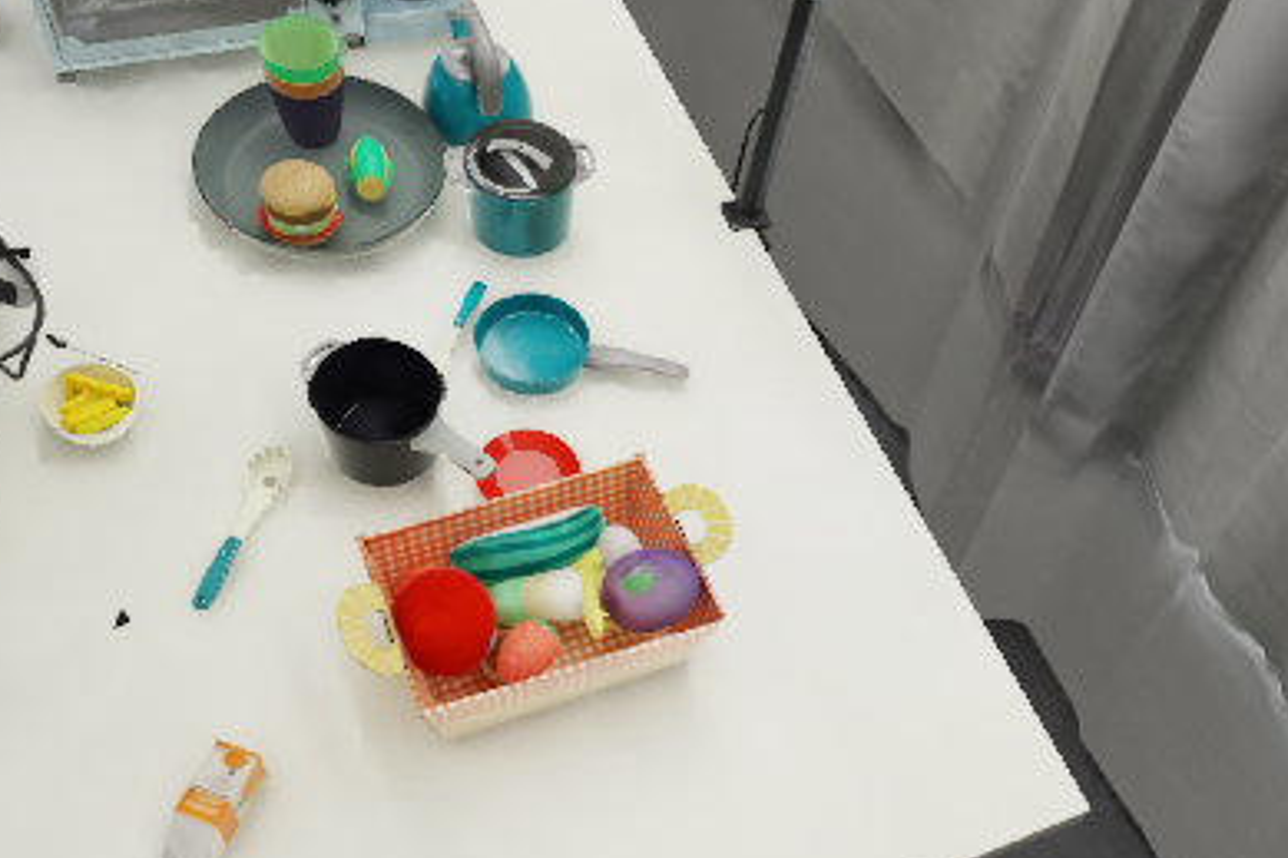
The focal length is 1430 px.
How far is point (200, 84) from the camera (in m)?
1.53
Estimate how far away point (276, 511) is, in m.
1.29
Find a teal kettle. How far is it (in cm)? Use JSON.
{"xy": [442, 94], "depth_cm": 149.0}
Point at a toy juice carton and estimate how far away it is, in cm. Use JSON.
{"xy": [197, 809], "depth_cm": 110.4}
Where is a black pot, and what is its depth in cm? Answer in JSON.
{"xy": [402, 429], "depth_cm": 134.4}
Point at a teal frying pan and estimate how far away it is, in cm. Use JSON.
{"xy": [524, 326], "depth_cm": 142.6}
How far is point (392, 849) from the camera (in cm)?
115.3
